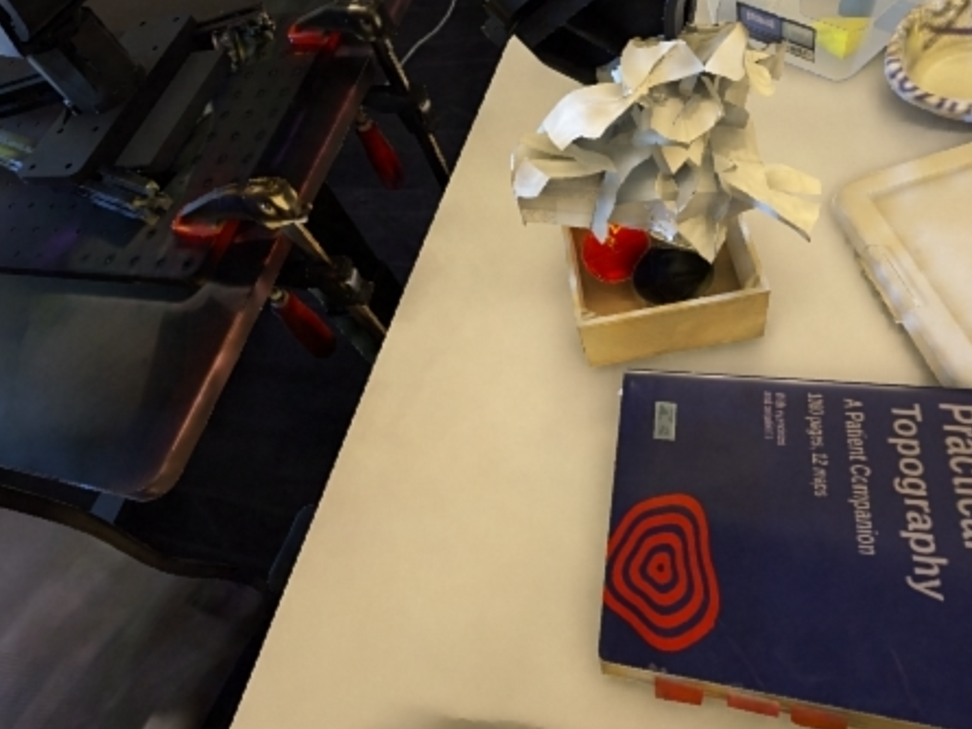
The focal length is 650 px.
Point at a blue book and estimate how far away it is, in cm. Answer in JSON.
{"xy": [818, 607], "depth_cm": 34.5}
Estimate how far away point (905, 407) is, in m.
0.390
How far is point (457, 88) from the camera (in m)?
1.977
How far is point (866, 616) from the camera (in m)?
0.338
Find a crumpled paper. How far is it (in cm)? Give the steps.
Position in the image: (625, 127)
Edges: (511, 184), (755, 130)
Span in the image = sqrt((755 - 511)^2 + (184 - 130)^2) = 250 px
Actual span: about 11.8 cm
Distance = focal length * actual span / span in the image = 650 * 11.8 / 250 = 30.7 cm
